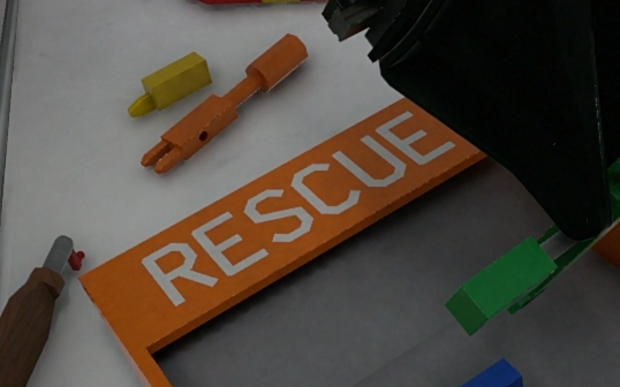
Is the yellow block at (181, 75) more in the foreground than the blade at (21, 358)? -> No.
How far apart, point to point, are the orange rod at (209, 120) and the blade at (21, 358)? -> About 16.4 cm.
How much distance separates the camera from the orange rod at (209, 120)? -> About 52.7 cm.
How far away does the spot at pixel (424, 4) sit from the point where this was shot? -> About 27.4 cm.
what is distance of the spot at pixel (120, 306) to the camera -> About 39.1 cm.
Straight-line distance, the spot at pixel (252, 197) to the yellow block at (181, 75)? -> About 15.6 cm.
